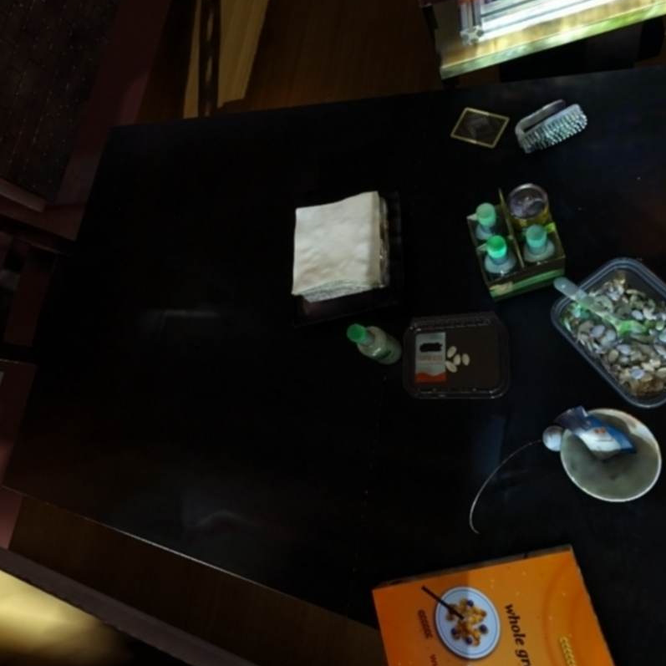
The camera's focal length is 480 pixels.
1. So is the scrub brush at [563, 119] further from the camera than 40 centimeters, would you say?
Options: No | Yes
Yes
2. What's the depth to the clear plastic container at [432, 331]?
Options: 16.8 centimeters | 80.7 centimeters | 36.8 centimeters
80.7 centimeters
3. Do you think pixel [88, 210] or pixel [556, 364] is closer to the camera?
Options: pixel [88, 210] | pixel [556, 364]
pixel [556, 364]
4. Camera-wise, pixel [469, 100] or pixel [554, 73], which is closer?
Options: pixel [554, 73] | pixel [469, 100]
pixel [469, 100]
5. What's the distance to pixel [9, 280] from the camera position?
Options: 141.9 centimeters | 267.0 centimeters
141.9 centimeters
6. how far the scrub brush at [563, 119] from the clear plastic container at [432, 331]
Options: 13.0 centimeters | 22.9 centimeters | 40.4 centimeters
40.4 centimeters
